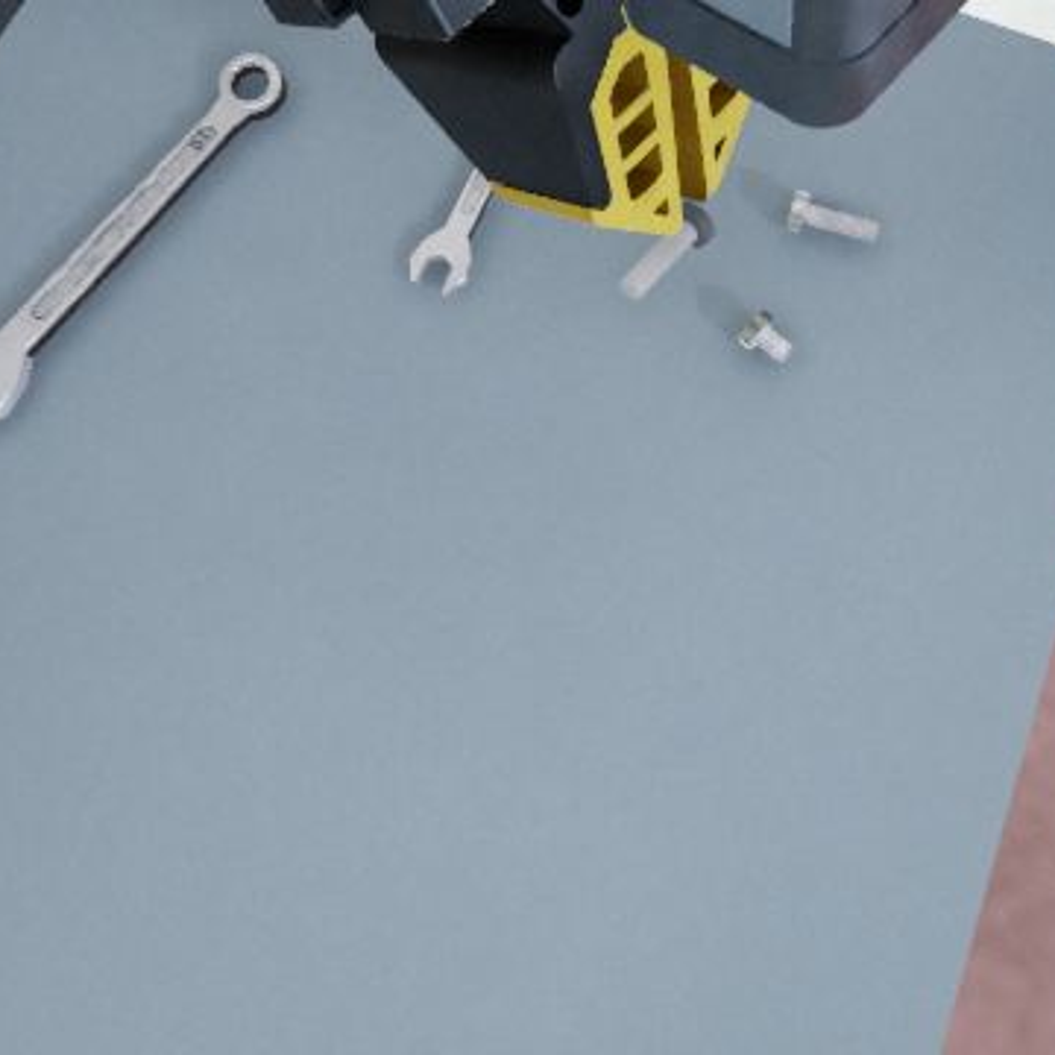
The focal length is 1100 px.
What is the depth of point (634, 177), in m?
0.233
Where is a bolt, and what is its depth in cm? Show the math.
Pixel: (701, 235)
Endpoints: (625, 292), (706, 212)
Span in pixels = sqrt((706 - 625)^2 + (292 - 212)^2) = 114 px
True span: about 2.6 cm
Distance = focal length * true span / span in pixels = 1100 * 2.6 / 114 = 25.1 cm
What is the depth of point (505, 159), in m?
0.223
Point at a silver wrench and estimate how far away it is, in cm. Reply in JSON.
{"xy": [159, 191], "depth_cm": 30.3}
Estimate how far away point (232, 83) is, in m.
0.314
